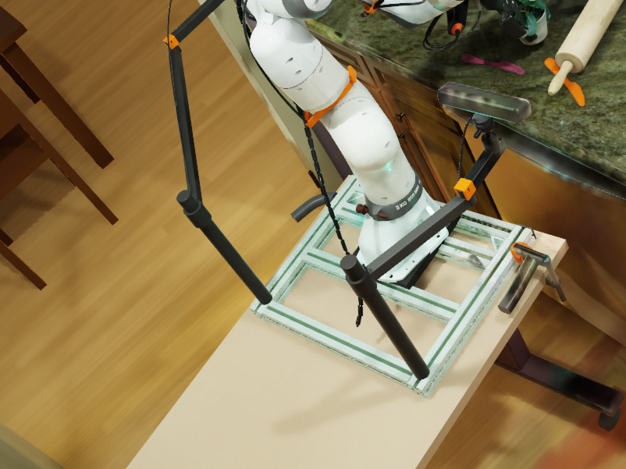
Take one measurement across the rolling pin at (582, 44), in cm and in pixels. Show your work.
True size ≈ 6.1 cm
Edges: (567, 36), (593, 51)
Size in the image = √((593 − 567)² + (51 − 36)²) = 30 px
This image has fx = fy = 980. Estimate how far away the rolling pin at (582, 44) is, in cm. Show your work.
Depth = focal length × true size / size in the image = 980 × 6.1 / 30 = 199.3 cm
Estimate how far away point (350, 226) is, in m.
2.31
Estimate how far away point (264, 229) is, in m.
3.54
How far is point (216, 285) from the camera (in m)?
3.48
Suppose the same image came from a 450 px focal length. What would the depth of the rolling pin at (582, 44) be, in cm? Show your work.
Depth = focal length × true size / size in the image = 450 × 6.1 / 30 = 91.5 cm
